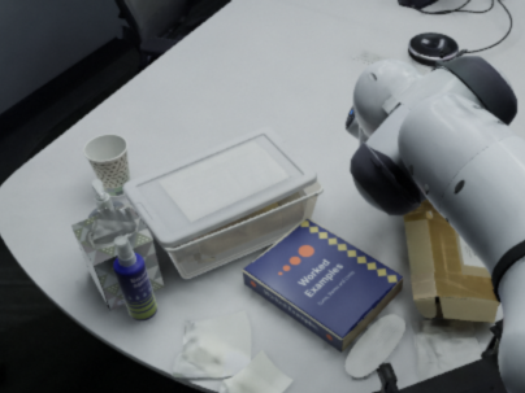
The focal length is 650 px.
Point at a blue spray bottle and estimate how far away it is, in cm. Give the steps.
Location: (138, 276)
Edges: (121, 291), (150, 281)
Apparent span = √((150 - 121)² + (291 - 281)²) = 31 px
Actual span ≈ 5.1 cm
Depth = focal length × actual span / apparent span = 650 × 5.1 / 31 = 106.9 cm
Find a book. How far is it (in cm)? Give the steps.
Location: (312, 292)
Edges: (272, 244), (375, 316)
Apparent span = √((375 - 272)² + (316 - 244)²) = 126 px
Actual span ≈ 24.4 cm
Depth = focal length × actual span / apparent span = 650 × 24.4 / 126 = 125.9 cm
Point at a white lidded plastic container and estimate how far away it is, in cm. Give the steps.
Location: (247, 240)
Edges: (174, 264), (316, 202)
Apparent span = √((316 - 174)² + (264 - 202)²) = 155 px
Actual span ≈ 30.2 cm
Depth = focal length × actual span / apparent span = 650 × 30.2 / 155 = 126.6 cm
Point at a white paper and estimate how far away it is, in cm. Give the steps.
Location: (228, 186)
Edges: (175, 201), (271, 157)
Apparent span = √((271 - 175)² + (201 - 157)²) = 106 px
Actual span ≈ 21.2 cm
Depth = focal length × actual span / apparent span = 650 × 21.2 / 106 = 130.0 cm
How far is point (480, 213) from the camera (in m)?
0.600
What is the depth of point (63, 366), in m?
1.938
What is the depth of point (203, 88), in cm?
166.7
